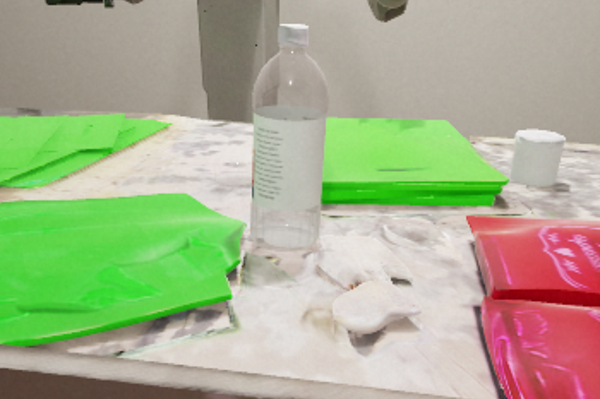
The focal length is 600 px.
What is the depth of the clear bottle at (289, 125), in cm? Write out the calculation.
Real size ≈ 22.0 cm
Opposite edges: (288, 251), (291, 46)
Size in the image = √((291 − 288)² + (251 − 46)²) = 205 px
Distance = focal length × real size / size in the image = 600 × 22.0 / 205 = 64.4 cm
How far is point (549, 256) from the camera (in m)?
0.64
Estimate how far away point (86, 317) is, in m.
0.52
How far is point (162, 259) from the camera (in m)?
0.62
